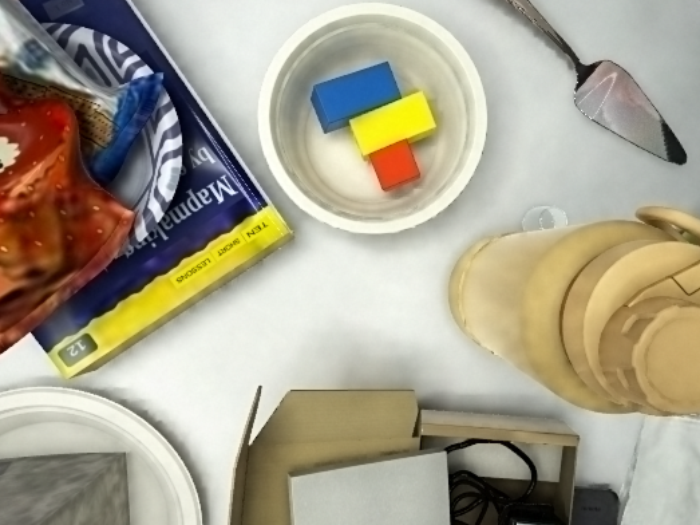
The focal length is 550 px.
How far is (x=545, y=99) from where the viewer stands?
43.4 centimetres

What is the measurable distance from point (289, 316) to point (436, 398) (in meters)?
0.136

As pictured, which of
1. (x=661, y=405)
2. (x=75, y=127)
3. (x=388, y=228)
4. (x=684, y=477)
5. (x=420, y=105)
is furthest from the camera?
(x=684, y=477)

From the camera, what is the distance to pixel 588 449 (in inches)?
17.15

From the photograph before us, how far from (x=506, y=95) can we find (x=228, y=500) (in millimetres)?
393

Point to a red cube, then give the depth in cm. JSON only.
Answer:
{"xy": [398, 154], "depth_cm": 39.9}

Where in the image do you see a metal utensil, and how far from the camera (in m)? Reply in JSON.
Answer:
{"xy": [629, 119], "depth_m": 0.430}

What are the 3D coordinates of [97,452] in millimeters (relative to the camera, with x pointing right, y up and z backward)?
(-197, -149, -437)

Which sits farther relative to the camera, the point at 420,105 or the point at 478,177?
the point at 478,177

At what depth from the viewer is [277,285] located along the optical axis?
17.21 inches

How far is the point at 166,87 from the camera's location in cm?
39.1

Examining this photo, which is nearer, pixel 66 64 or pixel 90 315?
pixel 66 64

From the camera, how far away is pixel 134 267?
1.287 feet

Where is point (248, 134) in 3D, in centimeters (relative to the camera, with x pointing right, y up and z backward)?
(-7.8, 9.9, -43.6)

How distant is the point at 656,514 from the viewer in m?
0.428

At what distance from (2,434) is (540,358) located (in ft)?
1.362

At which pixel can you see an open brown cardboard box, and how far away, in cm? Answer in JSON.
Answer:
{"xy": [317, 433], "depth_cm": 36.5}

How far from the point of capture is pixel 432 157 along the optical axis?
43.0cm

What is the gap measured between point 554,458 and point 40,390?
15.71 inches

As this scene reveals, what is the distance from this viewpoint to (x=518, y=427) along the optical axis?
0.398 meters
